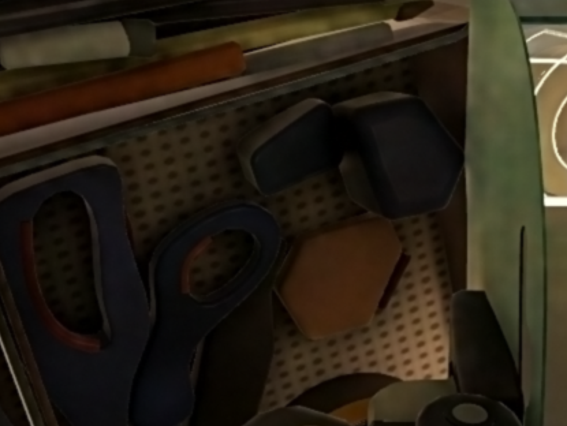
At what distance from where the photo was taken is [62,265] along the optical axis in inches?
13.53

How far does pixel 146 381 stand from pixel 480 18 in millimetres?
205

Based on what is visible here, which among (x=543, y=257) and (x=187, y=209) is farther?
(x=187, y=209)

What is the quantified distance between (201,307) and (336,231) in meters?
0.053

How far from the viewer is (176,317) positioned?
0.347 m

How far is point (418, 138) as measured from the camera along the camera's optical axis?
1.118ft

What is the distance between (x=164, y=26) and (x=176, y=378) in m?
0.111

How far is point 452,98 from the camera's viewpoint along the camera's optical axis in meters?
0.352

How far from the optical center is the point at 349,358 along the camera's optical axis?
38.9cm

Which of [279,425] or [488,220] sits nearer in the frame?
[279,425]

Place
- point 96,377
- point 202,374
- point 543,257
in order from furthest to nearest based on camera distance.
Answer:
point 202,374
point 96,377
point 543,257

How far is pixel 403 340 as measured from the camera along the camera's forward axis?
396 mm

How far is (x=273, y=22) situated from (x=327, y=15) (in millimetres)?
16

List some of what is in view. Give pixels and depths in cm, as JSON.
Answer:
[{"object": "black hexagonal block", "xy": [383, 161], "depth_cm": 33.7}, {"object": "tan hexagonal block", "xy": [319, 296], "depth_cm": 37.0}, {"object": "pale pen", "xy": [17, 53], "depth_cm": 28.4}, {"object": "blue scissors", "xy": [130, 359], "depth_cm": 33.9}]

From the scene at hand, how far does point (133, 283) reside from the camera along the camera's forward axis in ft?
1.096

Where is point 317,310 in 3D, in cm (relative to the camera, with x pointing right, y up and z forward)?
(1.2, -3.3, 37.1)

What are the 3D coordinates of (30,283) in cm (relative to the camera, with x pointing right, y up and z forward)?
(-7.4, -2.1, 32.4)

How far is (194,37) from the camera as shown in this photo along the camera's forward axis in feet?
1.002
